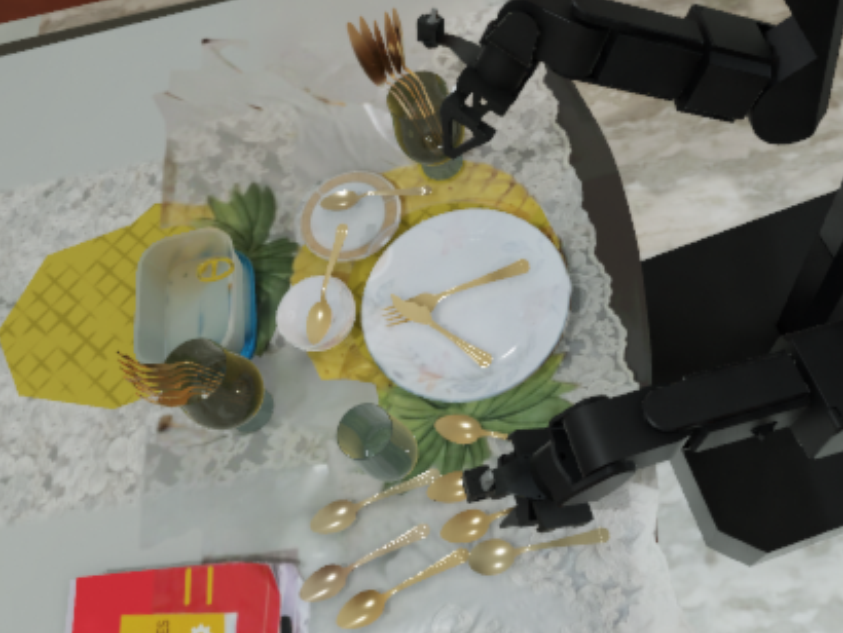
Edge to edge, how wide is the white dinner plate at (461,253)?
approximately 10.4 in
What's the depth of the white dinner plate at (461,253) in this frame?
approximately 38.5 in
